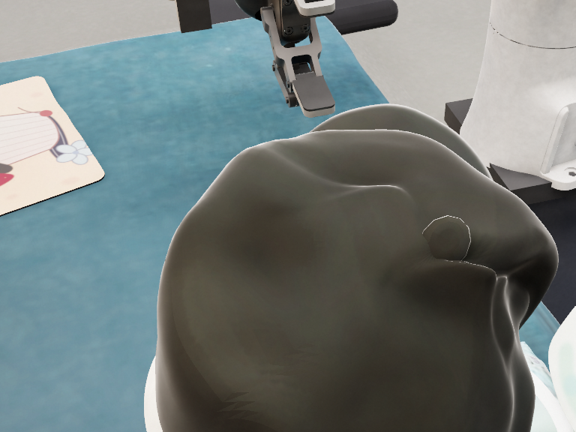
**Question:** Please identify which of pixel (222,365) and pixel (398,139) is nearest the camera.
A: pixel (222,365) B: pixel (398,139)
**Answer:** A: pixel (222,365)

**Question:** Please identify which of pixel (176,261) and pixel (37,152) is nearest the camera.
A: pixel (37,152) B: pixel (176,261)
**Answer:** B: pixel (176,261)

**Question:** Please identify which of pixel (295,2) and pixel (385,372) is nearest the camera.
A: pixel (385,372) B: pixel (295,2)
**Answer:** A: pixel (385,372)

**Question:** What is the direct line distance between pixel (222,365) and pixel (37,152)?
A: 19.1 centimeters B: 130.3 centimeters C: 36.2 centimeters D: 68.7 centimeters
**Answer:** D: 68.7 centimeters

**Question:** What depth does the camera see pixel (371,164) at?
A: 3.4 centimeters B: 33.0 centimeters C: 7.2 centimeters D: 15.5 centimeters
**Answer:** B: 33.0 centimeters

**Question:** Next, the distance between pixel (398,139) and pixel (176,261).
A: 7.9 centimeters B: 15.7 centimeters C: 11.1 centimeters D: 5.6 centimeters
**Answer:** C: 11.1 centimeters

